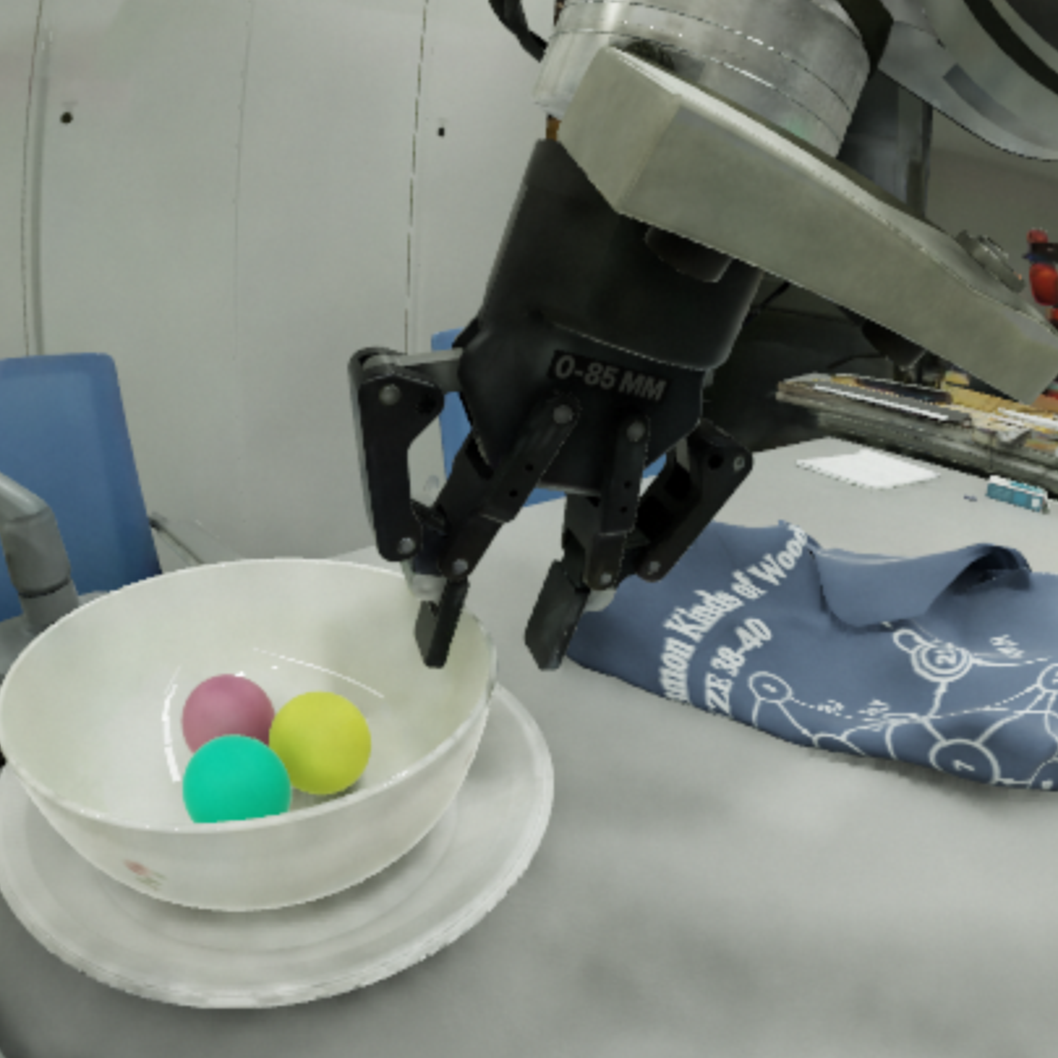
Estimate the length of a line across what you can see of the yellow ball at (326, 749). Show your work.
Actual size ~ 3.8 cm
Edge pixels: (295, 695), (347, 786)
Size in the image = sqrt((347 - 295)**2 + (786 - 695)**2) = 105 px
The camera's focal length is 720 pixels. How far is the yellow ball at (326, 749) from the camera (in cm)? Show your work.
Distance = focal length * actual size / size in the image = 720 * 3.8 / 105 = 26.1 cm
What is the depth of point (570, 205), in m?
0.161
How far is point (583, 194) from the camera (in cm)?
15.8
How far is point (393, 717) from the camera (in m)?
0.292
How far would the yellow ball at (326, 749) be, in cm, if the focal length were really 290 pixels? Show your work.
Distance = focal length * actual size / size in the image = 290 * 3.8 / 105 = 10.5 cm
